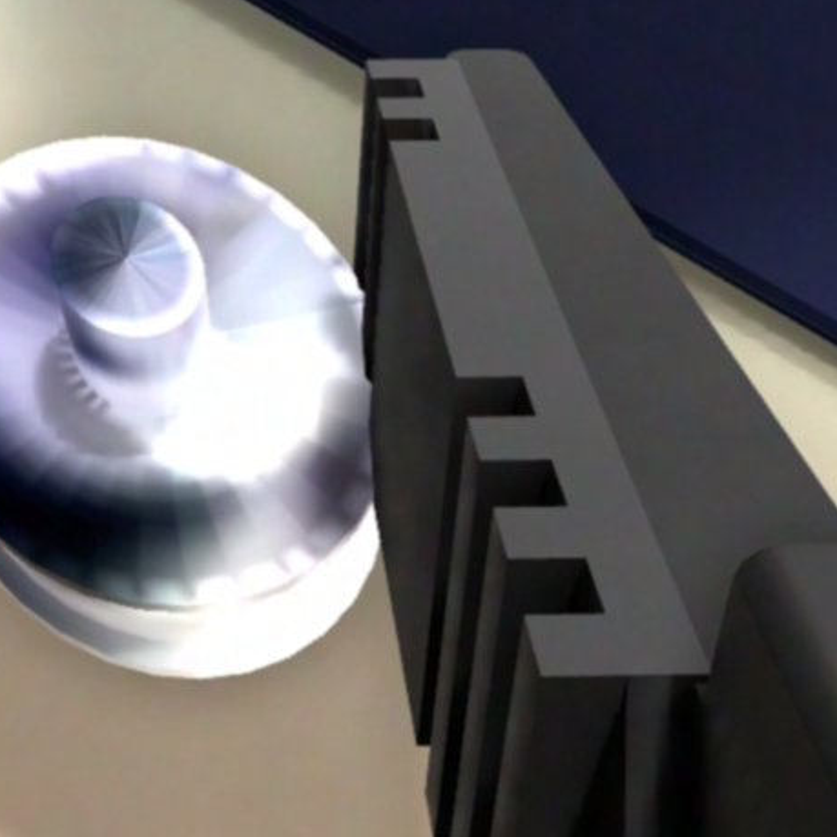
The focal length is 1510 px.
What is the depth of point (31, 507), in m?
0.064
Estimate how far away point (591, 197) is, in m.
0.055
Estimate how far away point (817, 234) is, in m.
0.093
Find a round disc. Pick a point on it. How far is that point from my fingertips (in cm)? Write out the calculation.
Where the fingertips would meet: pixel (143, 213), depth ~ 7.0 cm
Round disc: pixel (185, 491), depth ~ 6.4 cm
Forward = object depth - fingertip depth = 6.4 - 7.0 = -0.6 cm
Right of the fingertips ~ 0.2 cm
Down from the fingertips ~ 1.2 cm
Distance = sqrt(forward**2 + right**2 + down**2) = sqrt((-0.6)**2 + 0.2**2 + 1.2**2) = 1.4 cm
